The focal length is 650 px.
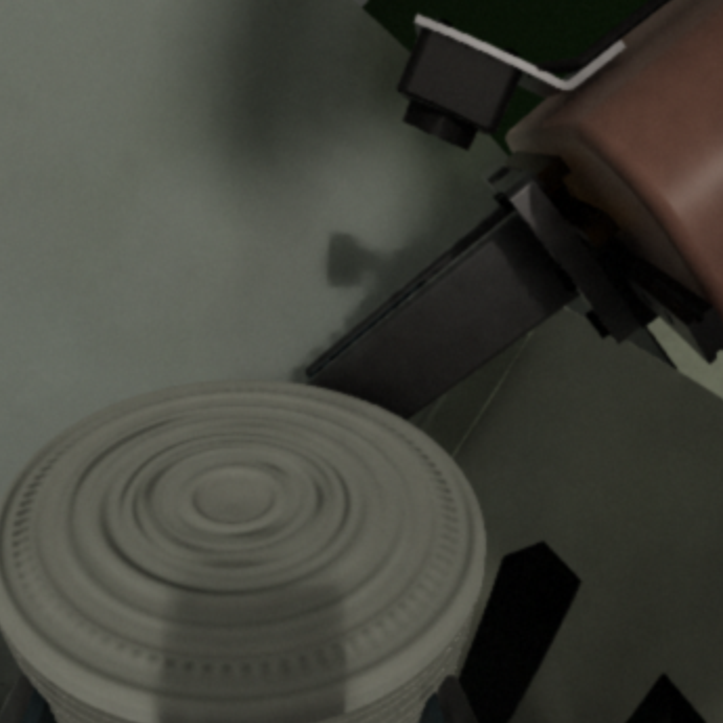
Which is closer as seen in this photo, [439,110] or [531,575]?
[439,110]

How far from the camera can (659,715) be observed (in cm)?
22.2

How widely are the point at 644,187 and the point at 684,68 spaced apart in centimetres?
2.1

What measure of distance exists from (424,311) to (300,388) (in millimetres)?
36

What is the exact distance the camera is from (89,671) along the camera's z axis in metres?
0.079

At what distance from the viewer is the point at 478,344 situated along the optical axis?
0.149 meters

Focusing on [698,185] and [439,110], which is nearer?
[698,185]

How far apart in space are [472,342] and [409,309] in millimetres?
16

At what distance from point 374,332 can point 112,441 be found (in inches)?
2.55

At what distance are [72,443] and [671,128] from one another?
0.127 meters

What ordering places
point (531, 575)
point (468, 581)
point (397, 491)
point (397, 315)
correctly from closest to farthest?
1. point (468, 581)
2. point (397, 491)
3. point (397, 315)
4. point (531, 575)

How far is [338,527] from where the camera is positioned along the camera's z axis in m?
0.113

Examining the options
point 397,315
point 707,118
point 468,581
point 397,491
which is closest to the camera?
point 707,118

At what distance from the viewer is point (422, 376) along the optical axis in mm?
154

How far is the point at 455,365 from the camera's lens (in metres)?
0.152

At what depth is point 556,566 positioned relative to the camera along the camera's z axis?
283 millimetres

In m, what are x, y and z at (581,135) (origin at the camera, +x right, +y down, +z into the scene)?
(0.034, -0.035, 0.093)

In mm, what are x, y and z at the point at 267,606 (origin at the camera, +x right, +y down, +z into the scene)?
(-14, 38, 94)

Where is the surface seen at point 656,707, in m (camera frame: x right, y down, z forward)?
(0.131, 0.136, 0.226)

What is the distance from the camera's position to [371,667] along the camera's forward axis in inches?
3.38

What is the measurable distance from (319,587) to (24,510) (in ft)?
0.194

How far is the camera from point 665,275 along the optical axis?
0.104 m
